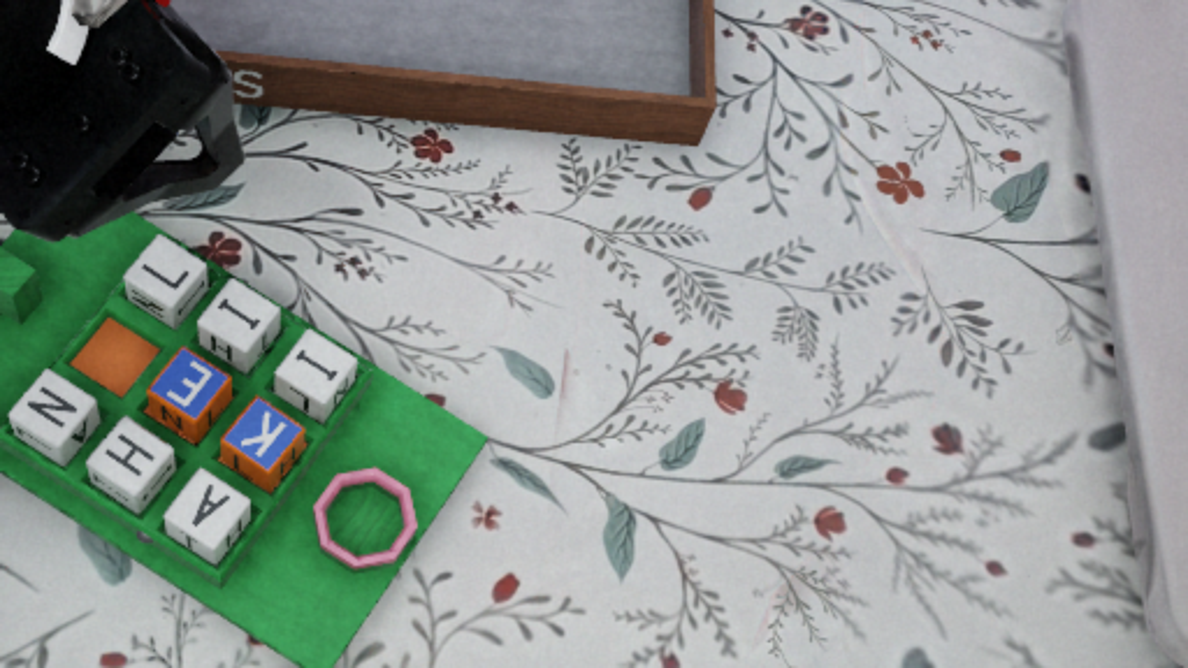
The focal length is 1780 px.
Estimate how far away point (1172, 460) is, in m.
0.610
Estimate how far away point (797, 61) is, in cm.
70.5
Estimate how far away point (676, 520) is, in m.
0.622
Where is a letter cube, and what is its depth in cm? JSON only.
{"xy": [42, 409], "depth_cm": 56.3}
